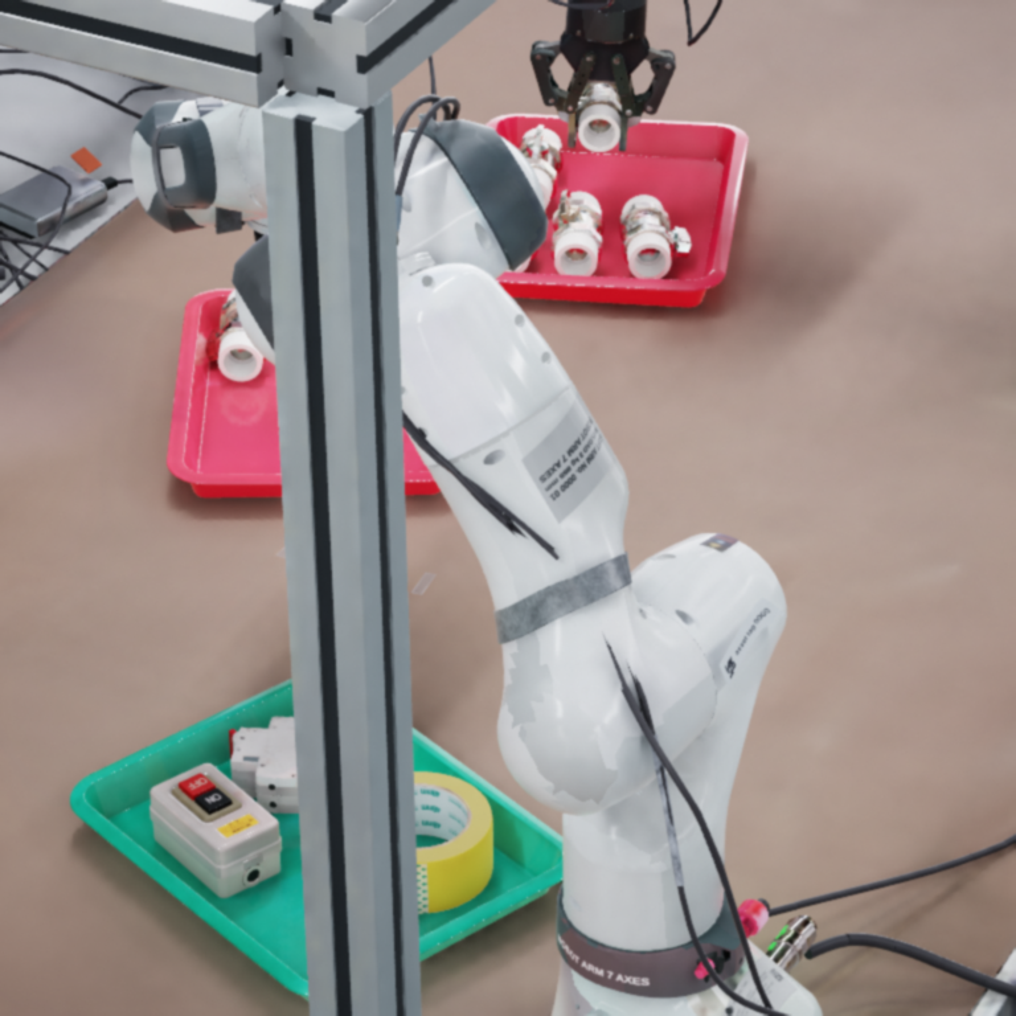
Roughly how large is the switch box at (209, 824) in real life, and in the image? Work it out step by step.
True size: about 11.1 cm
Edges: (162, 782), (269, 878)
Apparent size = sqrt((269 - 162)^2 + (878 - 782)^2) = 144 px
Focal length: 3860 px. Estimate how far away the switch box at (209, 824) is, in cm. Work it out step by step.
Distance = focal length * true size / apparent size = 3860 * 11.1 / 144 = 297.5 cm
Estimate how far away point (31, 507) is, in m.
3.360
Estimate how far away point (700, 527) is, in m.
3.323
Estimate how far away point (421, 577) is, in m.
3.264
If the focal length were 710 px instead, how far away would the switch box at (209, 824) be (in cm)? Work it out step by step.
Distance = focal length * true size / apparent size = 710 * 11.1 / 144 = 54.7 cm
